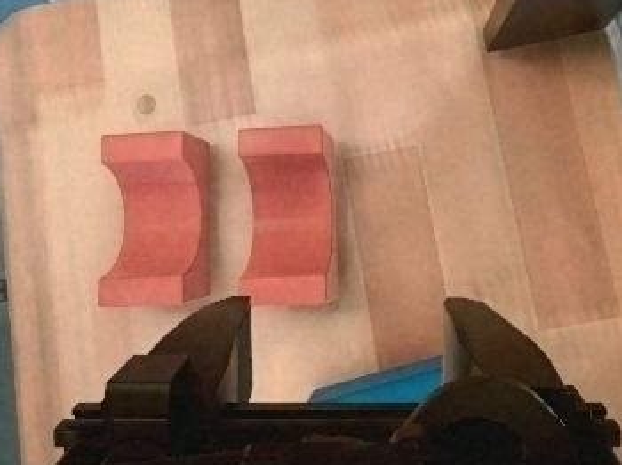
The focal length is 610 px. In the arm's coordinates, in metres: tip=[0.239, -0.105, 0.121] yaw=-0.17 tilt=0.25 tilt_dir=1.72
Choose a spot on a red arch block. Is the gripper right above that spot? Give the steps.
Red arch block: pixel (297, 220)
Spot straight below the gripper: (372, 312)
Error right in the picture ≈ -0.026 m
Error up in the picture ≈ 0.034 m
Picture right, in the arm's axes = (cos(yaw), sin(yaw)) = (cos(-0.17), sin(-0.17)) = (0.986, -0.169)
Picture up, in the arm's axes = (-sin(yaw), cos(yaw)) = (0.169, 0.986)
Move = error right * picture right + error up * picture up = -0.026 * (0.986, -0.169) + 0.034 * (0.169, 0.986) = (-0.020, 0.038) m
Goal = tip + move = (0.239, -0.105) + (-0.020, 0.038) = (0.219, -0.067) m
Distance to move = sqrt((-0.020)^2 + 0.038^2) = 0.043 m
Lined up (within 0.02 m)? 0.043 >= 0.02, so no
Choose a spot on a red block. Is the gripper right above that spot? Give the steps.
Red block: pixel (178, 244)
Spot straight below the gripper: (372, 312)
Error right in the picture ≈ -0.069 m
Error up in the picture ≈ 0.026 m
Picture right, in the arm's axes = (cos(yaw), sin(yaw)) = (cos(-0.17), sin(-0.17)) = (0.986, -0.169)
Picture up, in the arm's axes = (-sin(yaw), cos(yaw)) = (0.169, 0.986)
Move = error right * picture right + error up * picture up = -0.069 * (0.986, -0.169) + 0.026 * (0.169, 0.986) = (-0.064, 0.037) m
Goal = tip + move = (0.239, -0.105) + (-0.064, 0.037) = (0.175, -0.068) m
Distance to move = sqrt((-0.064)^2 + 0.037^2) = 0.074 m
Lined up (within 0.02 m)? 0.074 >= 0.02, so no
